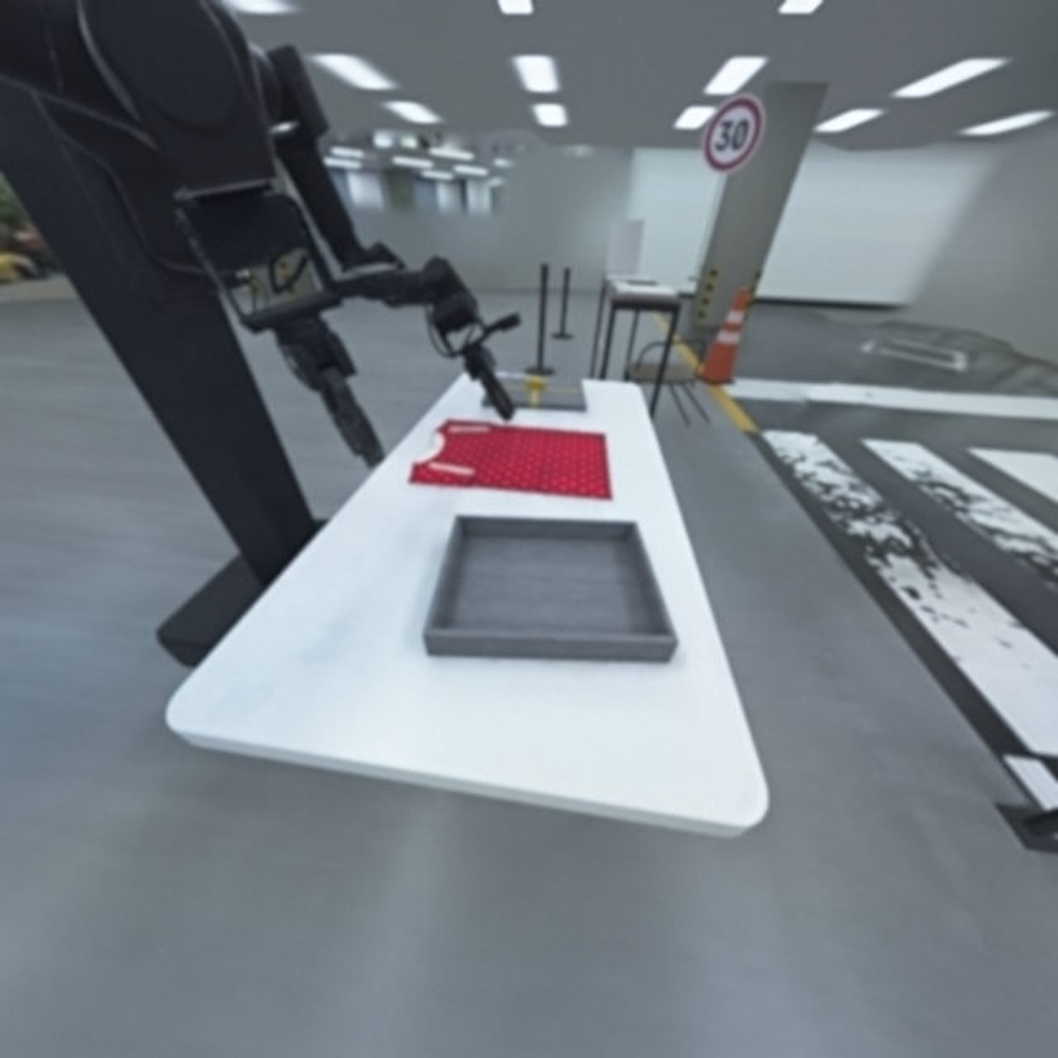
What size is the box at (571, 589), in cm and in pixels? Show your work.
True size ≈ 28.6 cm
Edges: (435, 585), (662, 592)
Apparent size = sqrt((662 - 435)^2 + (592 - 585)^2) = 227 px
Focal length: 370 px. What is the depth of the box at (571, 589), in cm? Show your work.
Distance from the camera = focal length * true size / apparent size = 370 * 28.6 / 227 = 46.6 cm
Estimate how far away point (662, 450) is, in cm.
251.6
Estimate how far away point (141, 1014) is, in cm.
67.4
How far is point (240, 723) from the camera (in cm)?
36.6
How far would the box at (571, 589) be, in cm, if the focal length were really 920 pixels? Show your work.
Distance from the camera = focal length * true size / apparent size = 920 * 28.6 / 227 = 115.9 cm
